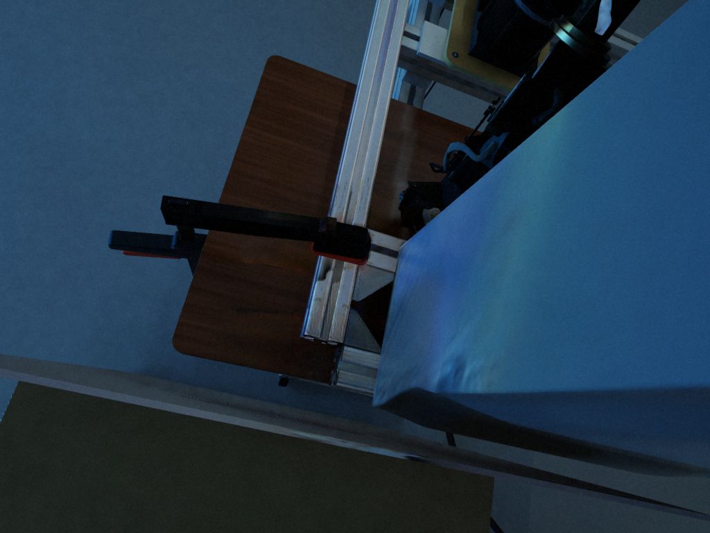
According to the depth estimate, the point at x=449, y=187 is 44.2 centimetres from the camera.
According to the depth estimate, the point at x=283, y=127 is 51.4 centimetres from the camera.
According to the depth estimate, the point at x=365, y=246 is 44.8 centimetres from the camera.
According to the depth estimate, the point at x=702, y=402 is 14.2 centimetres from the camera.
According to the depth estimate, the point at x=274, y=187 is 49.2 centimetres from the camera.
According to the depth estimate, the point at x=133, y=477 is 51.2 centimetres from the camera.
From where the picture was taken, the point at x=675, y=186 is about 15.2 centimetres away.
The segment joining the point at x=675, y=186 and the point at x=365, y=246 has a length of 31.3 centimetres.
